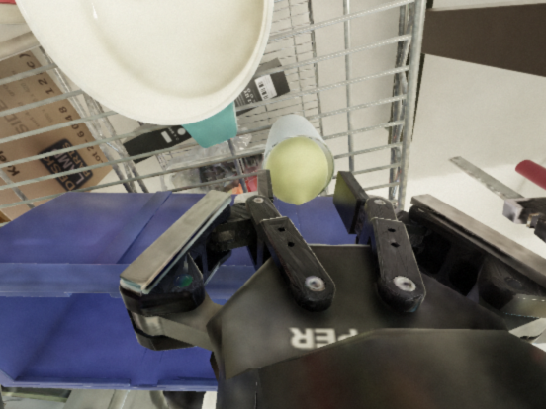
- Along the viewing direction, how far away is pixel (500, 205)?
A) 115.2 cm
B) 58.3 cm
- A
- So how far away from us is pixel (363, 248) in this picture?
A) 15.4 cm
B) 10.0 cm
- B
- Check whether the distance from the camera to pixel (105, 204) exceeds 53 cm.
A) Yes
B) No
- B
